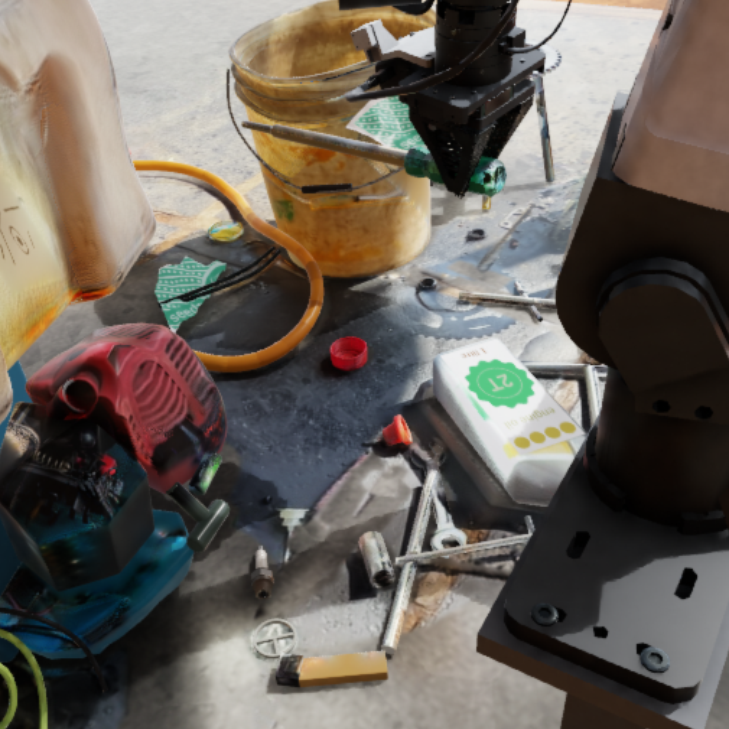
Estimate how far the orange hose at (x=230, y=191) lies from the white oil bottle at (x=500, y=435) in the physical scene. (in cm)
=> 70.8
From the camera, how far is the long green-handled screwdriver at (x=413, y=163)? (in cm)
=> 73.7
Determine whether the orange hose at (x=230, y=191) is positioned farther from the camera than the surface at (x=468, y=360).
=> Yes
How much distance separates the camera from the flat yellow-tan block at (x=360, y=666)? (in cm)
=> 64.4
Give me the depth of the surface at (x=559, y=544). (in cm)
=> 33.2
Please compute the straight-line distance between the surface at (x=68, y=221) and the surface at (x=26, y=624). (in cm)
=> 32.6
Which one is less deep in the scene, the surface at (x=68, y=221) or the white oil bottle at (x=500, y=435)?
=> surface at (x=68, y=221)
